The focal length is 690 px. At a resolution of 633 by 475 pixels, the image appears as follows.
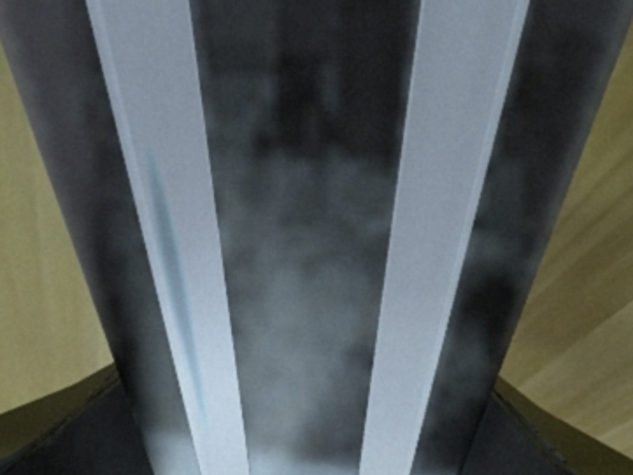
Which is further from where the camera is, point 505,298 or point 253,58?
point 505,298

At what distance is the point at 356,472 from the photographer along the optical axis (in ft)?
0.41

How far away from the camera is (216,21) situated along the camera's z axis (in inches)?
2.55

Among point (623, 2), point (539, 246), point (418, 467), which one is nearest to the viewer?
point (623, 2)

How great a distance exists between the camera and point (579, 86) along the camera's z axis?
6.7 cm

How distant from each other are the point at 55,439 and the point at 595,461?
0.07 m

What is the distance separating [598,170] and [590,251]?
0.05 meters

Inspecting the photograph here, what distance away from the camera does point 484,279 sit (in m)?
0.09

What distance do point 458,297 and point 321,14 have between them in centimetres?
4.2

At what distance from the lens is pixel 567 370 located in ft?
1.18

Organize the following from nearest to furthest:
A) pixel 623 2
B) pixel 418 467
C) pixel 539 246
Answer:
pixel 623 2, pixel 539 246, pixel 418 467

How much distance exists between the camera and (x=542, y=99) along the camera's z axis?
2.68 inches

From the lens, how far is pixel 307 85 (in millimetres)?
69

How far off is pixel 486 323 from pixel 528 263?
12 mm

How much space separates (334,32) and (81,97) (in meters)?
0.03

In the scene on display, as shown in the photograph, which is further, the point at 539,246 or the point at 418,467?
the point at 418,467

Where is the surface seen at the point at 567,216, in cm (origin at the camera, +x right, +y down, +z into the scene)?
(9.6, -0.8, 26.2)

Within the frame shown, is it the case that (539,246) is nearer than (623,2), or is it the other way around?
(623,2)

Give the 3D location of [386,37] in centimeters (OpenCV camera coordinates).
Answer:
(0.6, -1.8, 6.5)

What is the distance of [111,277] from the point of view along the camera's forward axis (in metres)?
0.09

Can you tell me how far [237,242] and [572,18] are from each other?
0.04 metres

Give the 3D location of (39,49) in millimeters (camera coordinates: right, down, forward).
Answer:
(-26, -18, 68)

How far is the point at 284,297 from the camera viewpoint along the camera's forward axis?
92 millimetres
